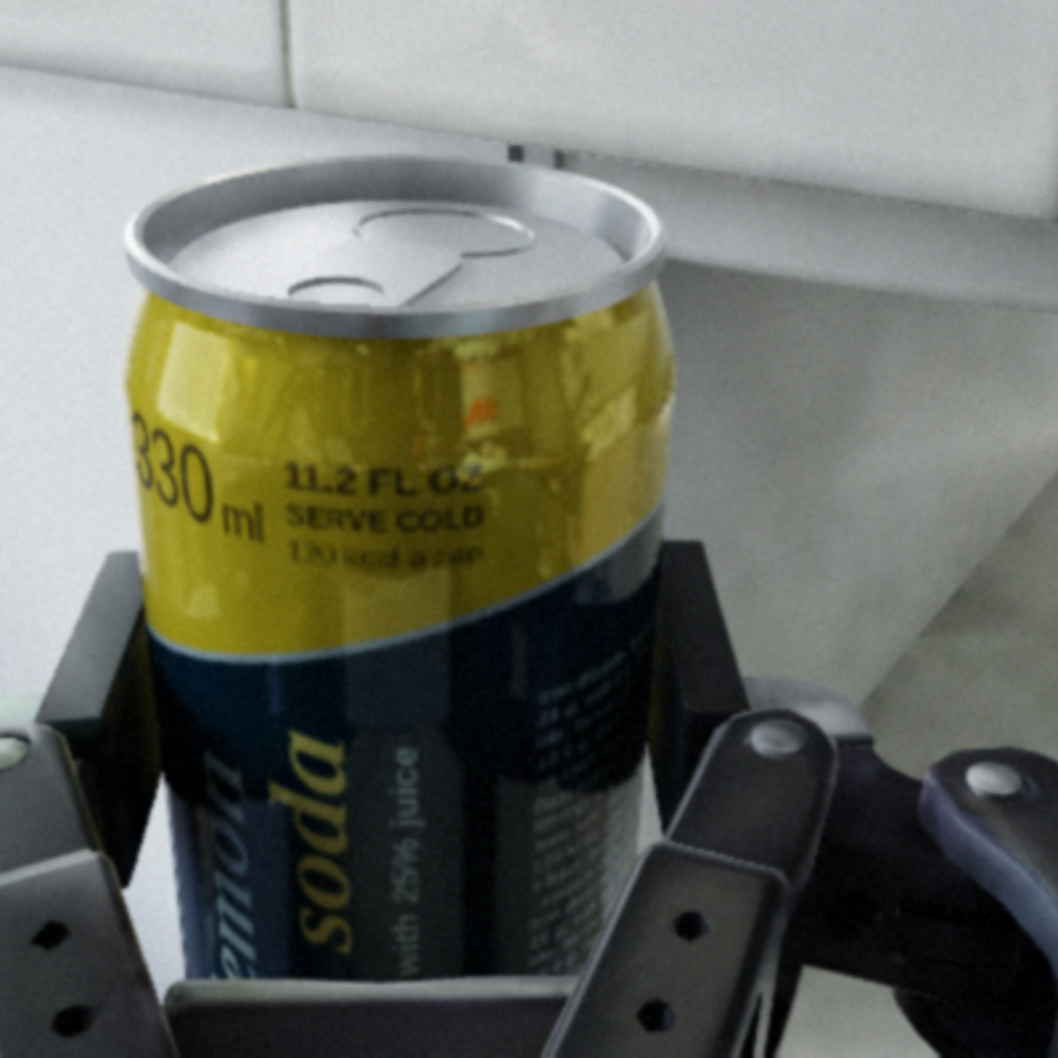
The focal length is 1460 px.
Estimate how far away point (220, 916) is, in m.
0.160
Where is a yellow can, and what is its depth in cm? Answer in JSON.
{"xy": [458, 633], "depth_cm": 13.5}
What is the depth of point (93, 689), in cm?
14.7
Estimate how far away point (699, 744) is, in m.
0.142
